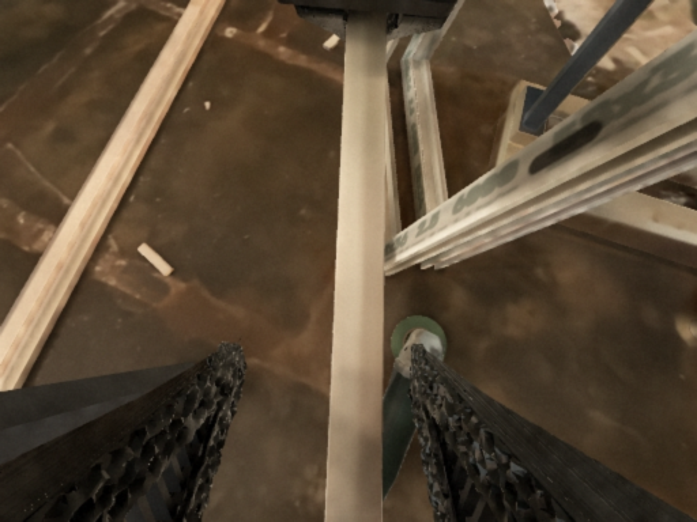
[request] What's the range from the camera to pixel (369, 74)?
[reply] 0.111 meters
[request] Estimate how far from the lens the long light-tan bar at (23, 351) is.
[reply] 0.452 meters
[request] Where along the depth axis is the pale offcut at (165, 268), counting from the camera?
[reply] 0.509 meters
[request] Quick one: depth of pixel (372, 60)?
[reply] 0.113 meters
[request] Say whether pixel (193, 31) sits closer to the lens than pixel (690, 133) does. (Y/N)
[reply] N
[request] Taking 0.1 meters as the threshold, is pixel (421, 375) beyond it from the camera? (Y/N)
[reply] N
